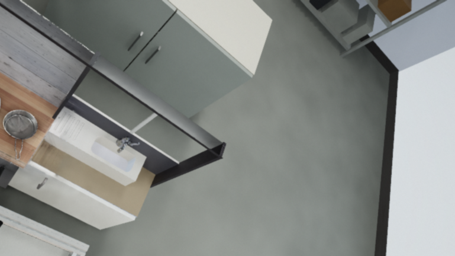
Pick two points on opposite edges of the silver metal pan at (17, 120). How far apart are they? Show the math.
Real span ≈ 8.6 cm
Opposite edges: (11, 136), (37, 126)
Apparent span = √((37 - 11)² + (136 - 126)²) = 28 px
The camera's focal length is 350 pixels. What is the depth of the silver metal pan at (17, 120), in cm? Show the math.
Distance from the camera = focal length × real span / apparent span = 350 × 8.6 / 28 = 107.5 cm
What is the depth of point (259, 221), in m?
2.40
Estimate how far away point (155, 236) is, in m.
1.92
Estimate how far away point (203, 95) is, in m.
1.82
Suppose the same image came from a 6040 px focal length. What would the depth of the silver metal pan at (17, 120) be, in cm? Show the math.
Distance from the camera = focal length × real span / apparent span = 6040 × 8.6 / 28 = 1855.1 cm
